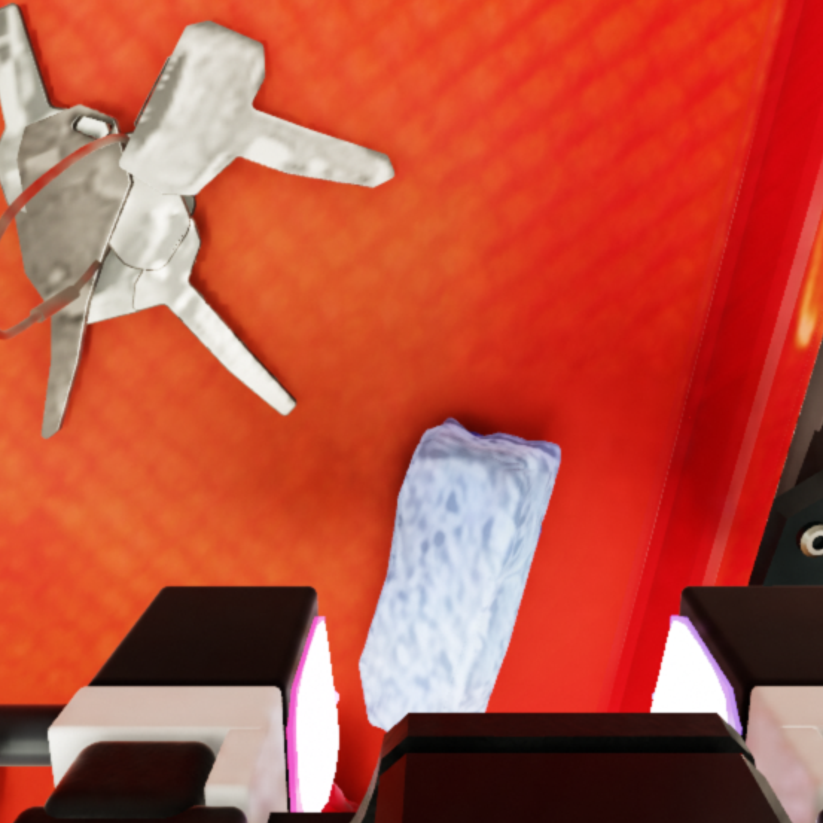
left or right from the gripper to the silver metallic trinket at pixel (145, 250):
Left.
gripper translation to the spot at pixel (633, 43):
3.0 cm to the right, 10.7 cm up and 4.9 cm forward.
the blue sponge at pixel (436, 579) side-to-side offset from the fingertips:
1.0 cm to the left.
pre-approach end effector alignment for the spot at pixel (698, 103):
4.4 cm to the right and 9.6 cm up.
